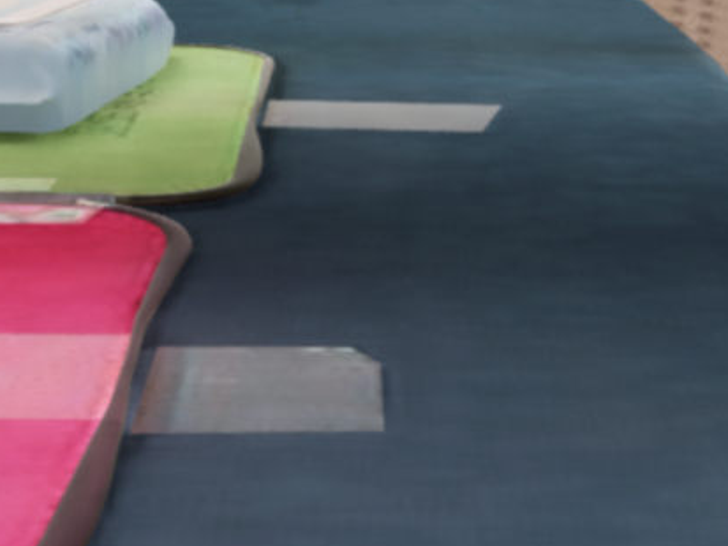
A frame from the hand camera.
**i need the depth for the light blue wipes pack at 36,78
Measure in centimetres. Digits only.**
61.0

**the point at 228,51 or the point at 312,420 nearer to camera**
point at 312,420

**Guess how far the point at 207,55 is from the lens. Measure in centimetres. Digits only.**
78.0

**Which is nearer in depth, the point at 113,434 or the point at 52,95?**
point at 113,434

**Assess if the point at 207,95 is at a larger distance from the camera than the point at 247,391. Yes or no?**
Yes

